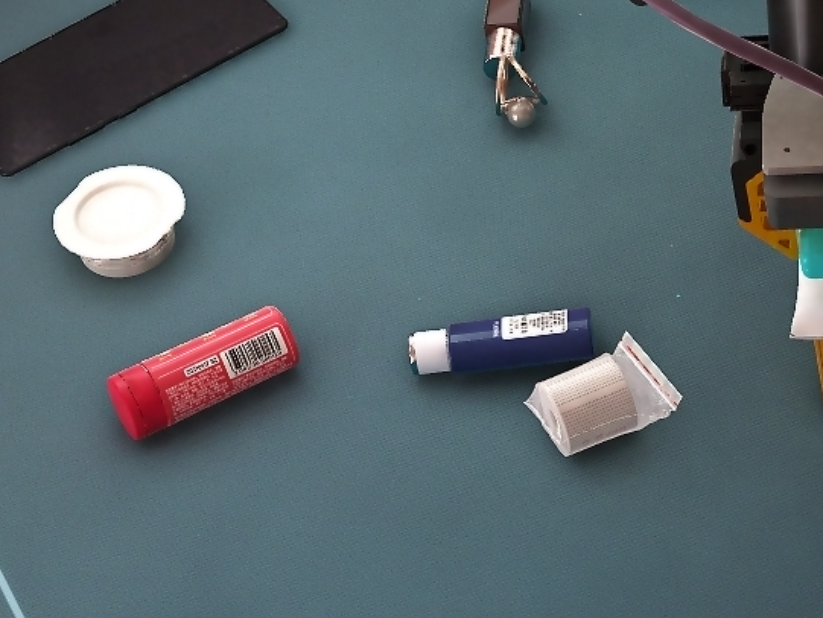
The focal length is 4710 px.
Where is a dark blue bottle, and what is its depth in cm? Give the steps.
Location: (533, 332)
Edge pixels: (447, 350), (593, 332)
Span in pixels = √((593 − 447)² + (350 − 332)²) = 147 px
Actual span ≈ 7.1 cm
Distance from the camera = focal length × actual span / span in pixels = 4710 × 7.1 / 147 = 227.5 cm
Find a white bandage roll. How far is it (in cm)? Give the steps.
Location: (597, 402)
Edge pixels: (547, 432), (657, 367)
Span in pixels = √((657 − 547)² + (432 − 367)²) = 128 px
Actual span ≈ 6.2 cm
Distance from the camera = focal length × actual span / span in pixels = 4710 × 6.2 / 128 = 228.1 cm
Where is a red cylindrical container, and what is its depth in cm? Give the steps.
Location: (184, 379)
Edge pixels: (158, 392), (290, 330)
Span in pixels = √((290 − 158)² + (392 − 330)²) = 146 px
Actual span ≈ 7.2 cm
Distance from the camera = focal length × actual span / span in pixels = 4710 × 7.2 / 146 = 232.3 cm
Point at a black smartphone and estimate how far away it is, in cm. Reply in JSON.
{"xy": [127, 34], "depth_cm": 252.6}
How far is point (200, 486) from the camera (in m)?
2.274
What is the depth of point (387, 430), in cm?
228.0
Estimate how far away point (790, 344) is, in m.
2.275
